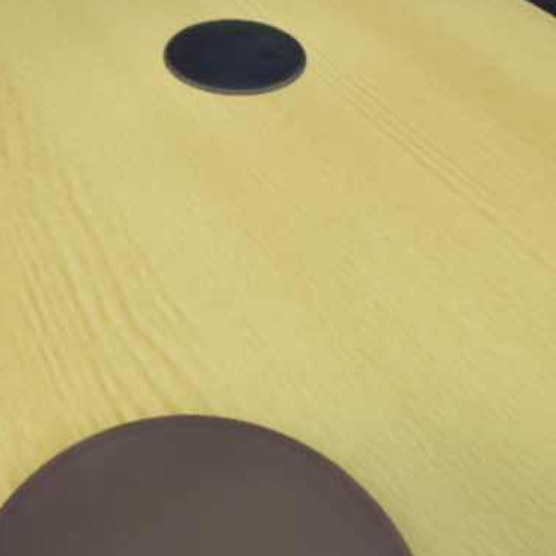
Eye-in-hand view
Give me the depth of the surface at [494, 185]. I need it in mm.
Looks like 274 mm.
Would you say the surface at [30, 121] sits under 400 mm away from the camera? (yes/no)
Yes.
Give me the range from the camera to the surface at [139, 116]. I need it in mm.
The camera is 285 mm from the surface at [139, 116].
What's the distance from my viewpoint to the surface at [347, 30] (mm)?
Roughly 347 mm from the viewpoint.
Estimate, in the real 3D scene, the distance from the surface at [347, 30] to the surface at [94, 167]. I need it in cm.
Looks like 14.5 cm.
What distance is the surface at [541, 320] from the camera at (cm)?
Roughly 23.0 cm.
